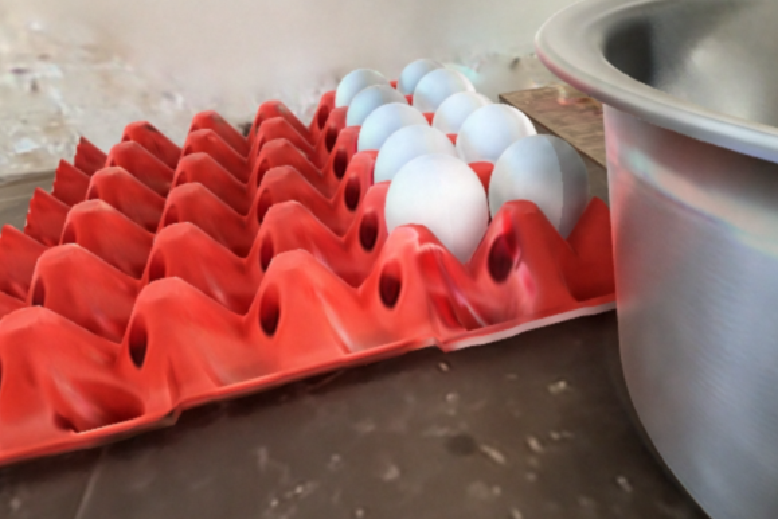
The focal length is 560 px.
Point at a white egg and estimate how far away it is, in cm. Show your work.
Pixel: (461, 195)
Opposite edges: (391, 183), (487, 221)
Size in pixels = √((487 − 391)² + (221 − 183)²) = 103 px
Real size ≈ 4.3 cm
Depth = focal length × real size ÷ size in pixels = 560 × 4.3 ÷ 103 = 23.4 cm
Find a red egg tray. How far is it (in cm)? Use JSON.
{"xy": [144, 234], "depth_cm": 28.4}
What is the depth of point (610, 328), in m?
0.227
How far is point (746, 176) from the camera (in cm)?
9.7
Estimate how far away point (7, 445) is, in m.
0.182
